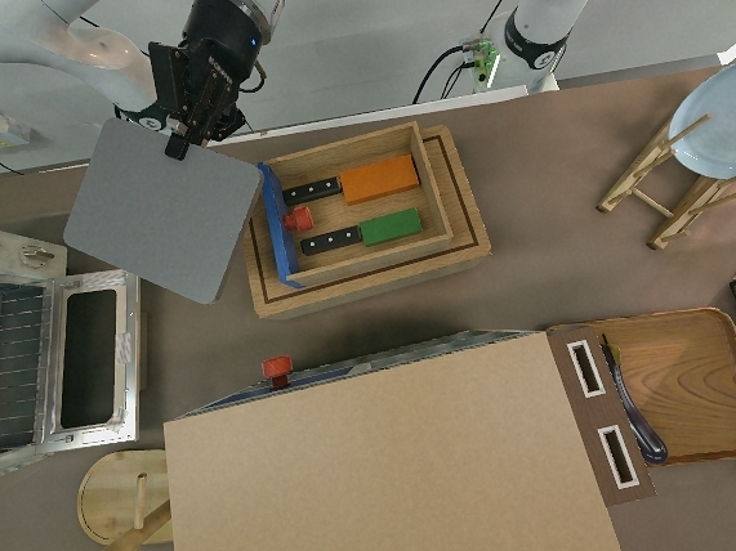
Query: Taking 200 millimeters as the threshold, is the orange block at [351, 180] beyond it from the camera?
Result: yep
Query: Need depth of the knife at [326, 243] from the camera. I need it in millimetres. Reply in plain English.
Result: Estimated at 403 millimeters.
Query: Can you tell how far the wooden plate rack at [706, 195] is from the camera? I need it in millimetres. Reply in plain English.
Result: About 475 millimeters from the camera.
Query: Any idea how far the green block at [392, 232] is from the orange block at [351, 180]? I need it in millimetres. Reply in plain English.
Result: They're about 94 millimeters apart.
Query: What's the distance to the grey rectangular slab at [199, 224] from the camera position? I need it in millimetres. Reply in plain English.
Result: Close to 340 millimeters.
